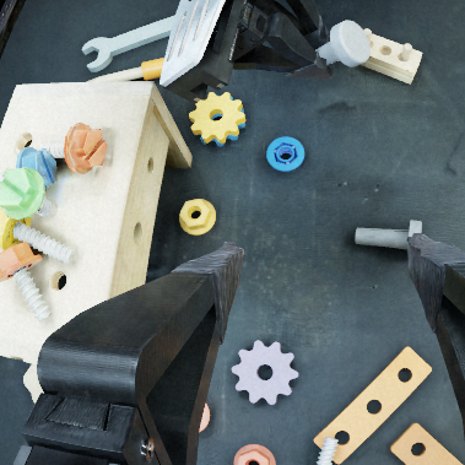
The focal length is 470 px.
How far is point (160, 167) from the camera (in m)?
0.36
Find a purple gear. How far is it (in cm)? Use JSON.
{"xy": [281, 379], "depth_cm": 35.1}
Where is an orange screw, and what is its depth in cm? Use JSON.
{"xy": [90, 152], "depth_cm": 28.1}
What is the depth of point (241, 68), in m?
0.31
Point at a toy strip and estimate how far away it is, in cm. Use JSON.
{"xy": [380, 387], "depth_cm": 34.9}
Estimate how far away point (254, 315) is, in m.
0.38
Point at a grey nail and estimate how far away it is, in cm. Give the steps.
Location: (350, 36)
Edge pixels: (328, 64), (363, 30)
Span in the image = sqrt((363 - 328)**2 + (64 - 30)**2) = 49 px
Actual span ~ 3.5 cm
Distance = focal length * actual span / span in the image = 470 * 3.5 / 49 = 33.6 cm
